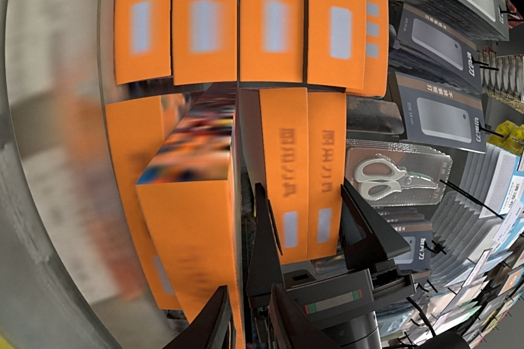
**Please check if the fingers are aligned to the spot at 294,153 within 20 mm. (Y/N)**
N

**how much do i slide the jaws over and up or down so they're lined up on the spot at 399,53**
243 mm right and 180 mm up

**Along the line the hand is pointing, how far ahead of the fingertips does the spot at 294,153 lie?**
About 73 mm

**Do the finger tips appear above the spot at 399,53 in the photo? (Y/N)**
N

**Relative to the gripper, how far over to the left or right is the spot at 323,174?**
52 mm right

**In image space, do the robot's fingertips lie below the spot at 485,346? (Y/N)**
N

